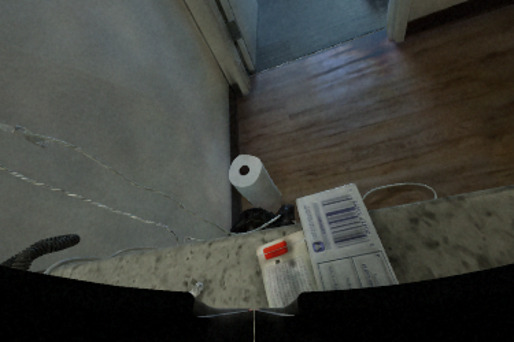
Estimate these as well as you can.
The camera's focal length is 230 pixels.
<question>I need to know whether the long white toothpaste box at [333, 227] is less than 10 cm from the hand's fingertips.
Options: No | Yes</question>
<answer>Yes</answer>
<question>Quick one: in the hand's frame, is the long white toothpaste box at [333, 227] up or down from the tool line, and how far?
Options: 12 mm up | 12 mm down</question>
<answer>12 mm up</answer>
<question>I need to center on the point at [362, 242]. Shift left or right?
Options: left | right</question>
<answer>right</answer>
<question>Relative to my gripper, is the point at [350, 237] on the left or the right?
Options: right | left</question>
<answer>right</answer>
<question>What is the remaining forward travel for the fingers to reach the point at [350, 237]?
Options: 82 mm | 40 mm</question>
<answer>40 mm</answer>
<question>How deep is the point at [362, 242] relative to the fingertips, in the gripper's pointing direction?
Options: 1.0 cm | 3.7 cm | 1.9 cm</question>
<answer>3.7 cm</answer>
